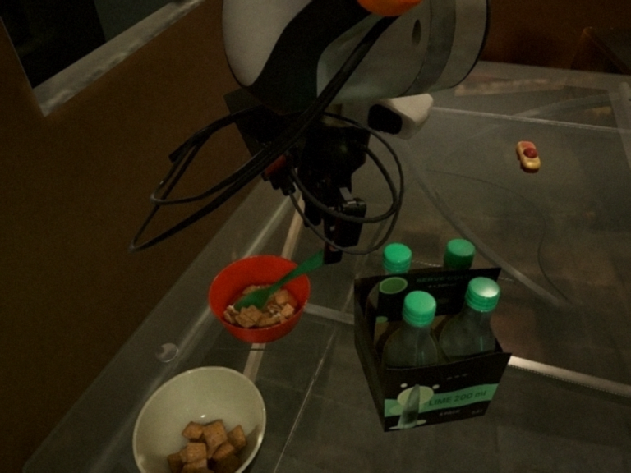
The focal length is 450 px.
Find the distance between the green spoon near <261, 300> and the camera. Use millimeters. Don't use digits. five hundred sixty-three millimetres
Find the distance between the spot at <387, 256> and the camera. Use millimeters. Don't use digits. three hundred ninety-nine millimetres
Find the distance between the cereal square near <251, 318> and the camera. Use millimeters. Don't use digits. five hundred thirty millimetres
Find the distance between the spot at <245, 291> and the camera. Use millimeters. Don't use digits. five hundred eighty millimetres
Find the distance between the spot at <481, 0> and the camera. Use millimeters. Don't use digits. two hundred eighty-eight millimetres
